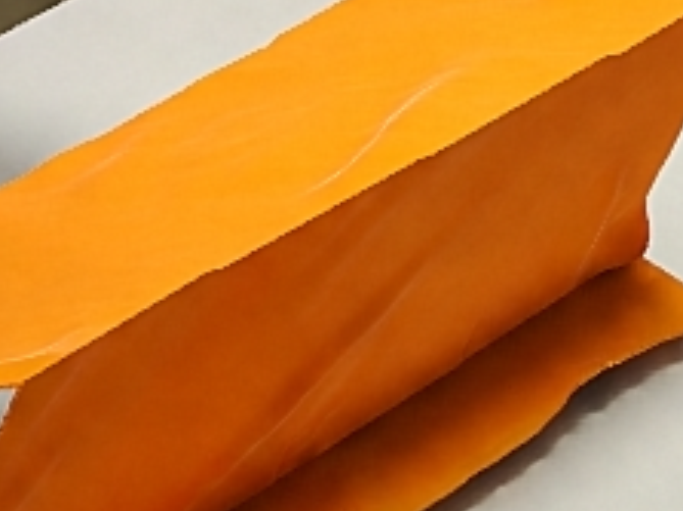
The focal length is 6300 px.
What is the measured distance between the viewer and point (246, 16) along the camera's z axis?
2.852 meters

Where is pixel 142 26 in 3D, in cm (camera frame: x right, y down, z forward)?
(-9.0, -10.3, 283.1)

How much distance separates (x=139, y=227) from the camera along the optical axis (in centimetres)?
221.8

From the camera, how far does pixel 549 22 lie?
2428 millimetres

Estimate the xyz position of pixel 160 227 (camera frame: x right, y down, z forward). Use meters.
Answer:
(-0.064, -0.010, 2.215)

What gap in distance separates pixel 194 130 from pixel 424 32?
5.13 inches

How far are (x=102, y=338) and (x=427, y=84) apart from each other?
305mm

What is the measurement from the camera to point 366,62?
240.2 cm

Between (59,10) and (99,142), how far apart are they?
0.504 meters

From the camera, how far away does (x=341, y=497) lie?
91.87 inches

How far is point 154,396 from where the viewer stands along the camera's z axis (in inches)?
85.47

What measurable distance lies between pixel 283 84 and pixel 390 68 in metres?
0.041

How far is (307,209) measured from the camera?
2.211m

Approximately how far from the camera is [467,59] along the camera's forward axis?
238.1 centimetres

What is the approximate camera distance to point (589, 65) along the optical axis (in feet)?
7.739

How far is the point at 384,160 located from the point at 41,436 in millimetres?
213

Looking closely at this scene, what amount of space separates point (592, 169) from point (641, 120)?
0.034 m

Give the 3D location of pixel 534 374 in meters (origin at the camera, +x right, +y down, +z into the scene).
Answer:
(0.075, 0.047, 2.457)
